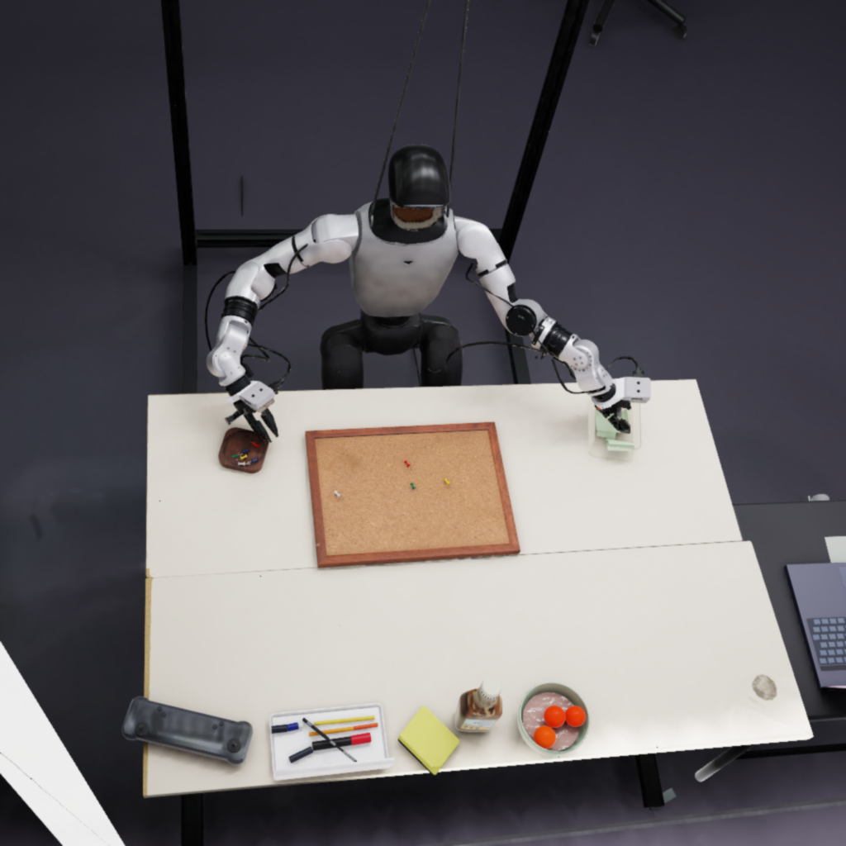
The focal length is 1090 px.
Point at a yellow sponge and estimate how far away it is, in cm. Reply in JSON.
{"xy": [428, 750], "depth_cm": 190.0}
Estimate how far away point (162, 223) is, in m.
3.462
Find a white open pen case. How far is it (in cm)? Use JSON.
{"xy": [287, 743], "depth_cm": 189.4}
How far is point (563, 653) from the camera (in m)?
2.057
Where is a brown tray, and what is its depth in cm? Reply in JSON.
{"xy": [230, 448], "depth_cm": 218.2}
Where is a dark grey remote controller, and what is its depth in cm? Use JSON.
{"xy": [230, 748], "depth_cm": 184.6}
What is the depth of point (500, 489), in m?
2.210
